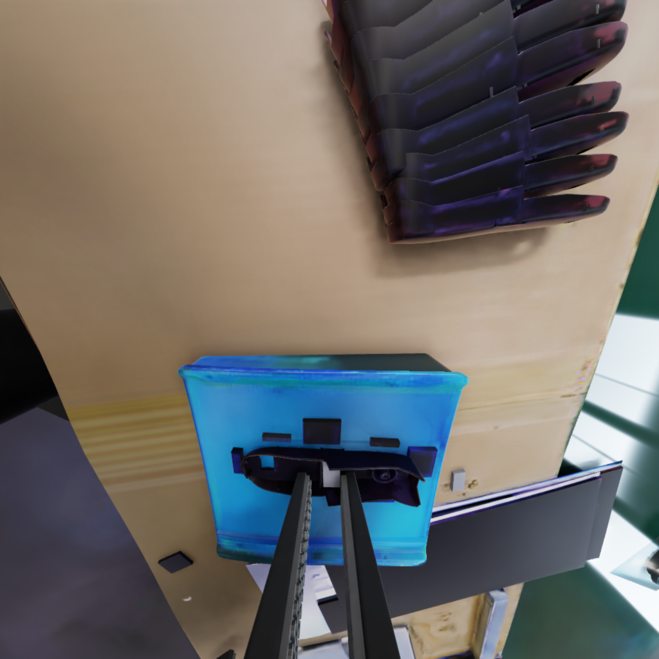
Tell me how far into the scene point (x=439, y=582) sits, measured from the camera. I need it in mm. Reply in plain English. Looks like 195 mm.
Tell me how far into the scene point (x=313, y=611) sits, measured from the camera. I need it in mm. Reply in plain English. Looks like 194 mm.
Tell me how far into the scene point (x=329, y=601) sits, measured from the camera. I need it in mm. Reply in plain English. Looks like 190 mm.
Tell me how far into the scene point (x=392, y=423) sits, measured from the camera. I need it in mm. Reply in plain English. Looks like 113 mm.
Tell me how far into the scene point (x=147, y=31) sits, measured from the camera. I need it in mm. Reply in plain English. Looks like 79 mm.
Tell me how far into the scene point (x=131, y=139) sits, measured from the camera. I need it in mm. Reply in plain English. Looks like 87 mm.
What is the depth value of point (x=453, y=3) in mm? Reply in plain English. 64 mm.
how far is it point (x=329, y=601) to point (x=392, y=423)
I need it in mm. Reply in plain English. Close to 225 mm.
